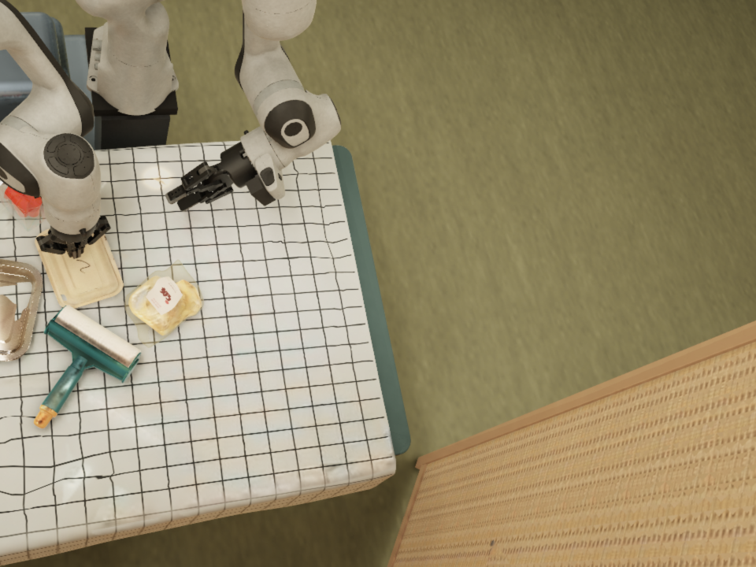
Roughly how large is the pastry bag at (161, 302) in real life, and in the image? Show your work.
Actual size ≈ 14.2 cm
Opposite edges: (134, 323), (193, 279)
Size in pixels = √((193 - 134)² + (323 - 279)²) = 74 px
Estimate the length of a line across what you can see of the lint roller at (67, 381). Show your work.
Actual size ≈ 20.1 cm
Opposite edges: (39, 427), (103, 326)
Size in pixels = √((103 - 39)² + (427 - 326)²) = 120 px
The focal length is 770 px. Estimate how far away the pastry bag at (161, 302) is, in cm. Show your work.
Distance from the camera = focal length × actual size / size in pixels = 770 × 14.2 / 74 = 147.8 cm
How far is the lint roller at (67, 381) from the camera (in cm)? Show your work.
Distance from the camera = focal length × actual size / size in pixels = 770 × 20.1 / 120 = 129.0 cm
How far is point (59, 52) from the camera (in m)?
1.653
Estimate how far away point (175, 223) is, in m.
1.526
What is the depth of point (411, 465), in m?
2.231
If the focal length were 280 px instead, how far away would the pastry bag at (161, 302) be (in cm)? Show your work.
Distance from the camera = focal length × actual size / size in pixels = 280 × 14.2 / 74 = 53.7 cm
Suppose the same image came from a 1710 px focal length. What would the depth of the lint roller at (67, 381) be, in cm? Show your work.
Distance from the camera = focal length × actual size / size in pixels = 1710 × 20.1 / 120 = 286.4 cm
